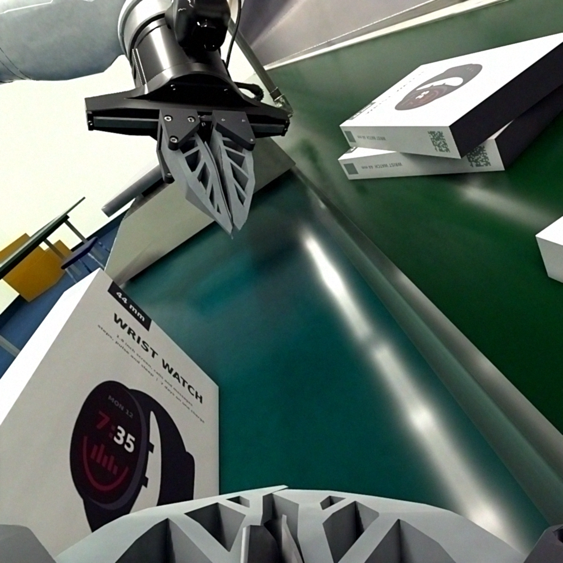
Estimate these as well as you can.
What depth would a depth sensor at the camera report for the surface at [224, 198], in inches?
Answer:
10.2 inches
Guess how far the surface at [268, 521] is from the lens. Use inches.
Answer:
2.8 inches
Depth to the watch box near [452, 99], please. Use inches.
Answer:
10.5 inches
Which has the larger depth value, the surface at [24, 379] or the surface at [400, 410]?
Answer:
the surface at [400, 410]
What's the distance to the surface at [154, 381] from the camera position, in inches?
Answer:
7.2 inches
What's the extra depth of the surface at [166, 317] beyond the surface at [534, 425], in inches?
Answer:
9.7 inches
